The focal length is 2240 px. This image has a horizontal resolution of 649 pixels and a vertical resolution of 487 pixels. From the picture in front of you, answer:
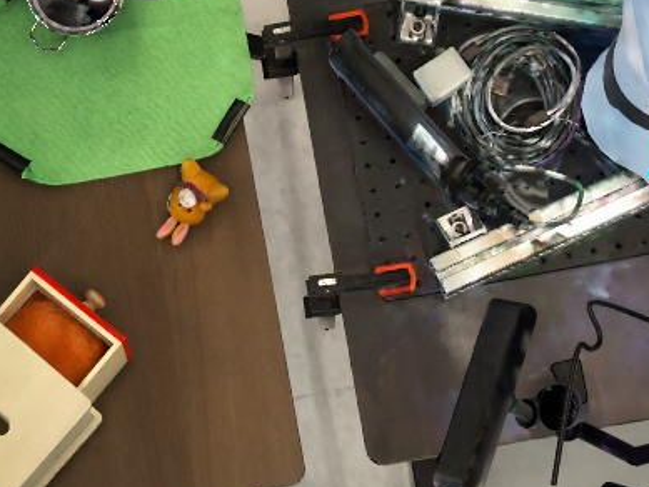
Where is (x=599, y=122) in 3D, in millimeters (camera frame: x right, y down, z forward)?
(265, -117, 2160)

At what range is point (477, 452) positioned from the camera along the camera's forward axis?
1.90m

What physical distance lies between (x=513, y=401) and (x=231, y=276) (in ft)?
1.28

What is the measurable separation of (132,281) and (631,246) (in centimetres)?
49.7

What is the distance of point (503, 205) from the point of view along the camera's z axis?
2177mm

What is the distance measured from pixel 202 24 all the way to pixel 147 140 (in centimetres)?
13.4

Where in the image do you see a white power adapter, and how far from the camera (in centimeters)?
(432, 80), 223.9 centimeters

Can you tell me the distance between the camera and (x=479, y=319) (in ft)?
7.29

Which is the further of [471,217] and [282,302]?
[282,302]

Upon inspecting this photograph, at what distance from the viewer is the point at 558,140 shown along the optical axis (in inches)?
88.00

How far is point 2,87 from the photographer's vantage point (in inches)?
89.87

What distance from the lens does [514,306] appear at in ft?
6.34

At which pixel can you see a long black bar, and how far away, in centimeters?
(376, 89), 220.6 centimeters

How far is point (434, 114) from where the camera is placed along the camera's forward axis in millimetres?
2254

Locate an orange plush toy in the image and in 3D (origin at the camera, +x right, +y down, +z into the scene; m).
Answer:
[192, 187], at (-0.131, -0.056, 2.232)

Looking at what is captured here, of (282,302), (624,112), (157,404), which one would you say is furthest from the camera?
(282,302)

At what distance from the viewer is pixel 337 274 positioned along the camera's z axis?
218.8 cm

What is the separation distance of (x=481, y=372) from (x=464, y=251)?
0.28 meters

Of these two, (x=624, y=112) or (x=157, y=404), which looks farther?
(x=157, y=404)

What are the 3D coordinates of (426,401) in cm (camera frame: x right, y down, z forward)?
(10.0, 15.5, 220.6)
